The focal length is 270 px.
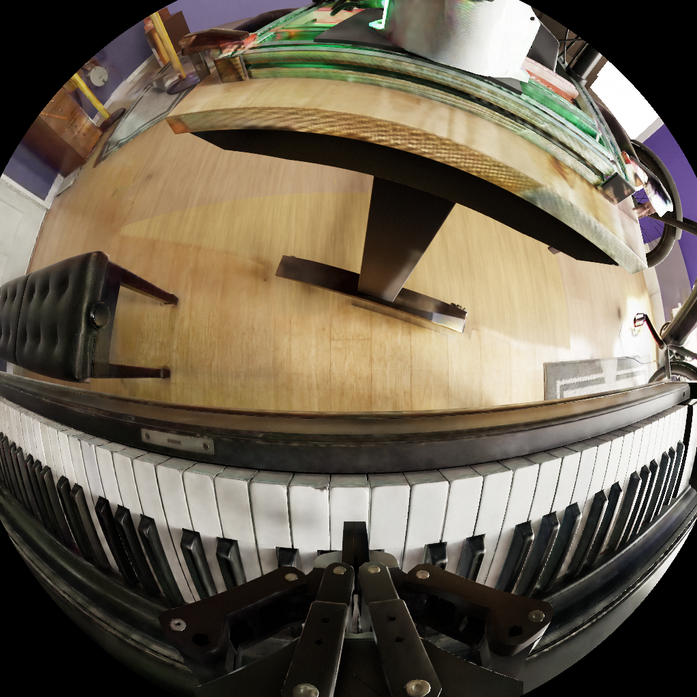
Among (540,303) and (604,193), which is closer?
(604,193)

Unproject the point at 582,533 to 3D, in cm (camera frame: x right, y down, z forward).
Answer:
(21.6, 17.1, 13.5)

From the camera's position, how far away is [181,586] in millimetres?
127

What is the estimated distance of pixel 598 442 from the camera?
0.149 meters

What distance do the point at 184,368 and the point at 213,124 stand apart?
0.898 meters

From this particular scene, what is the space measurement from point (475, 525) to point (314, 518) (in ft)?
0.345

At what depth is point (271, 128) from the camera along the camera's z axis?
203 millimetres

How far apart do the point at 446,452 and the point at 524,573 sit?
0.149m

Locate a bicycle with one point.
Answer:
(645, 317)

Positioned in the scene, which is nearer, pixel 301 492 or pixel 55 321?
pixel 301 492

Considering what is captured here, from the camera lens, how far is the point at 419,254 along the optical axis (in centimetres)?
45.7

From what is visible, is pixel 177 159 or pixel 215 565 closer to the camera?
pixel 215 565

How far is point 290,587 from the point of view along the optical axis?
0.220ft

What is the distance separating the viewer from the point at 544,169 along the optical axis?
0.558ft

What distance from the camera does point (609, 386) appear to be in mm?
896

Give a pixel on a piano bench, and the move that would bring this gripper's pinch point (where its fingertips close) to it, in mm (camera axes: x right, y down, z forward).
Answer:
(49, 309), offset (-846, -213, 281)

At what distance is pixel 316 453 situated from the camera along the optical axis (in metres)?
0.157

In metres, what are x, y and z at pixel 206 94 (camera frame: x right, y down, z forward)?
(-0.166, -0.297, 0.178)

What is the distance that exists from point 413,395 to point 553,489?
0.758 metres
